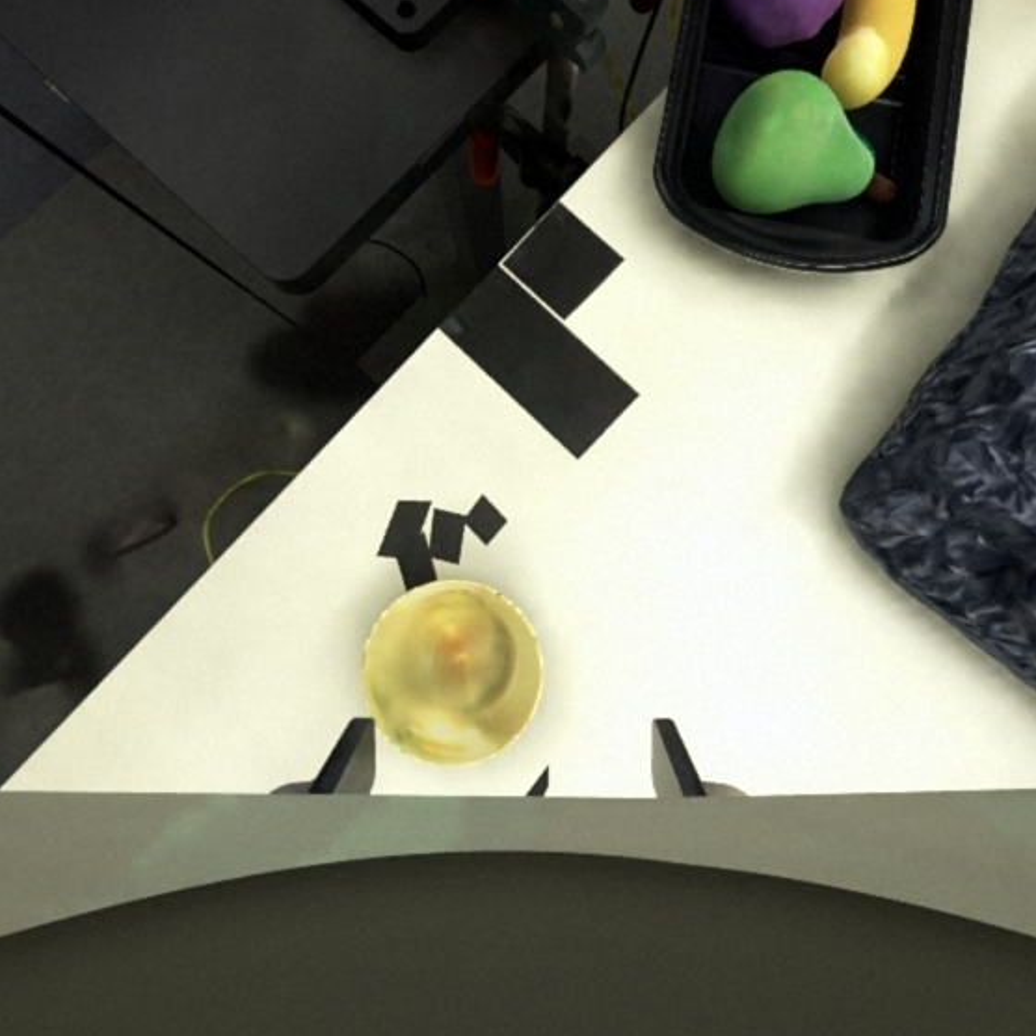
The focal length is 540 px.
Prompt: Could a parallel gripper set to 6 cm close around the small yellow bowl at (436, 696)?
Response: no

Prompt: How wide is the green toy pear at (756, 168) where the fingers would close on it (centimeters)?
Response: roughly 7 cm

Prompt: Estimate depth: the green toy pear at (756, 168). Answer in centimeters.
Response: Approximately 26 cm.

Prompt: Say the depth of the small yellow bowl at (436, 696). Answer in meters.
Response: That's 0.27 m.

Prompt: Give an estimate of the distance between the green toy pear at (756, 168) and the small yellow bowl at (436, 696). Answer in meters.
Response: About 0.30 m, straight-line.

